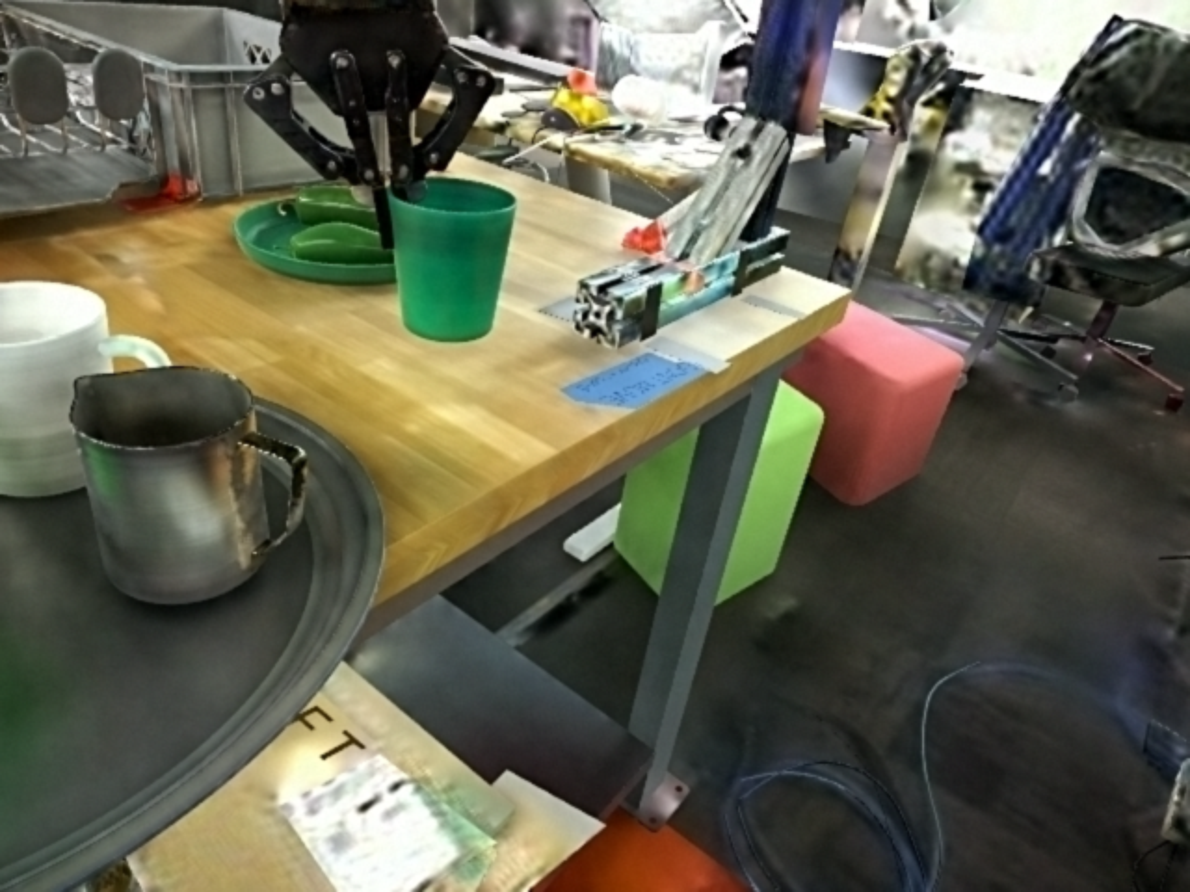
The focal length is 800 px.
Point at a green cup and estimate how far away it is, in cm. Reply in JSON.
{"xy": [437, 307], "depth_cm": 47.2}
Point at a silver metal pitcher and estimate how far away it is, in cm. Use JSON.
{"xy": [185, 428], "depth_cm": 36.3}
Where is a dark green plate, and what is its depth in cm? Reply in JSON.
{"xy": [255, 233], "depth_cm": 71.8}
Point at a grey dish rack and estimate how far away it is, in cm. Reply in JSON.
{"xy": [73, 67], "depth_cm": 67.1}
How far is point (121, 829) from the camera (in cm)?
25.1
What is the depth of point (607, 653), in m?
1.380
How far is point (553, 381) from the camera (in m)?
0.567
